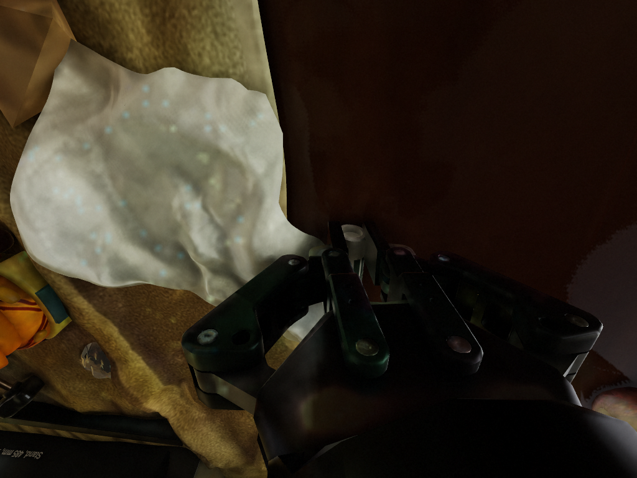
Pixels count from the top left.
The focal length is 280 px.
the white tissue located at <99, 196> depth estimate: 135 mm.
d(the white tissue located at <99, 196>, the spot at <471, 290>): 176 mm.
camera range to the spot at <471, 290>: 120 mm.
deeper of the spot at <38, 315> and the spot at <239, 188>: The spot at <38, 315>.
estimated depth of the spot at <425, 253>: 178 mm.
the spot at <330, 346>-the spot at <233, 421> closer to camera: The spot at <330, 346>.
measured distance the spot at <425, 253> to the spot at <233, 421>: 274 mm.
